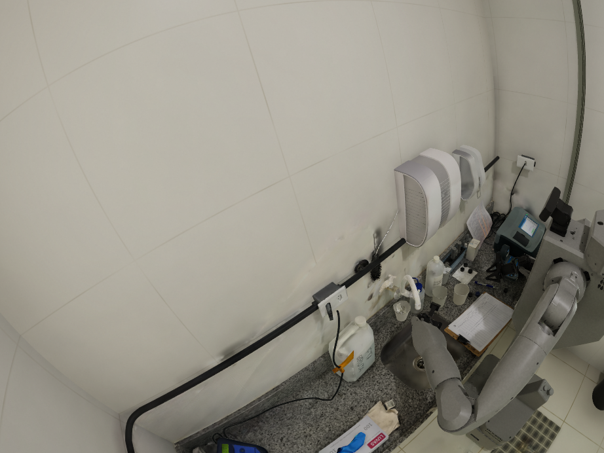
A string stretched from the white glove box at x=371, y=437 to the white printed sheet at x=477, y=230 would measure 132.2 centimetres.
The picture puts the white detergent bottle at x=435, y=277 at a depth of 118.7 centimetres.
Relative to the camera, the white printed sheet at x=477, y=230 is deeper than the white glove box at x=371, y=437 by 70.0 centimetres.
The segment joining the white detergent bottle at x=435, y=277 and the brown clipboard at x=480, y=319 has a length of 31.4 centimetres.
Measured in 3D, the distance from pixel x=95, y=271 to pixel x=339, y=53 is 83.8 centimetres.
